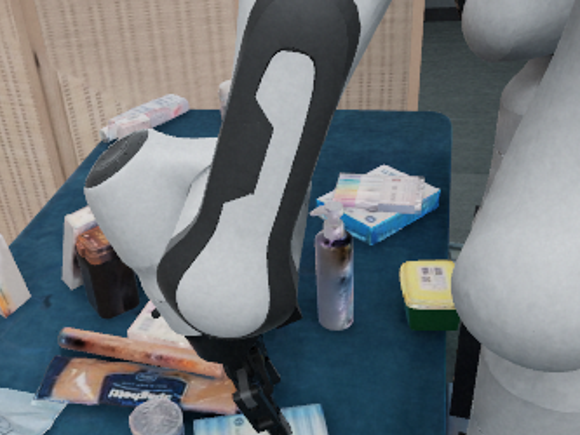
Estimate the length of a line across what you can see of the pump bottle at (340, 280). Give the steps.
Real size: about 4.4 cm
Endpoints: (317, 280), (353, 280)
Size in the image = 353 - 317 = 36 px
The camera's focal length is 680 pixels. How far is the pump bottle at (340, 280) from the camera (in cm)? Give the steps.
Depth = focal length * real size / size in the image = 680 * 4.4 / 36 = 83.1 cm
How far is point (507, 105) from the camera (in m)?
0.892
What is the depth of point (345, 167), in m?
1.245
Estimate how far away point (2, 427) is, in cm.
78.2
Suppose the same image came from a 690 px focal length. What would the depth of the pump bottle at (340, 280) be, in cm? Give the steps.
Depth = focal length * real size / size in the image = 690 * 4.4 / 36 = 84.3 cm
